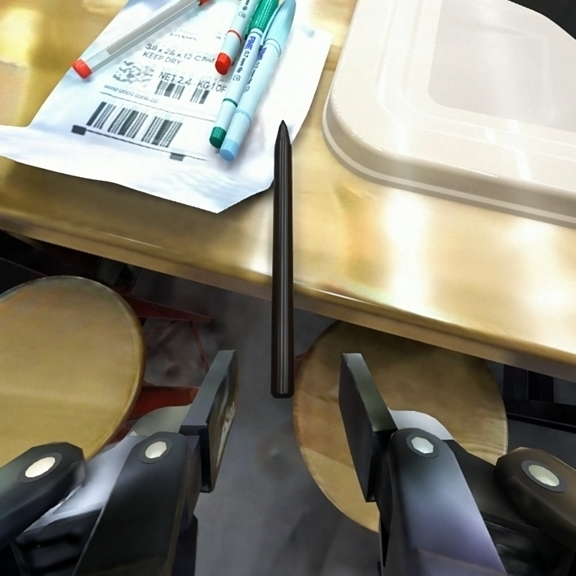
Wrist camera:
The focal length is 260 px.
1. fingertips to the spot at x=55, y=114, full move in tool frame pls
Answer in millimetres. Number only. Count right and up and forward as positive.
-140, +118, +91
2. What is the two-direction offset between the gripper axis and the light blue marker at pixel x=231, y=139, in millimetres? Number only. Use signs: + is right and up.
-30, +98
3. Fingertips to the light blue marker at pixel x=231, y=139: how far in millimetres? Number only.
121
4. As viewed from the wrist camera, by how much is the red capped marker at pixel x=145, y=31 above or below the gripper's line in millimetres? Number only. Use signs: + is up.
+177
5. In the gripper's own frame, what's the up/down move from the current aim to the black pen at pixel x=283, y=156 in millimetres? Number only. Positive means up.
+90
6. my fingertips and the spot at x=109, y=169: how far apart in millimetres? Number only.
112
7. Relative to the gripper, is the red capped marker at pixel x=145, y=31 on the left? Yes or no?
yes
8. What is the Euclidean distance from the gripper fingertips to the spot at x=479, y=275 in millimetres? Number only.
109
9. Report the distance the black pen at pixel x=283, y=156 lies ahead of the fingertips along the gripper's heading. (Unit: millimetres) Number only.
66
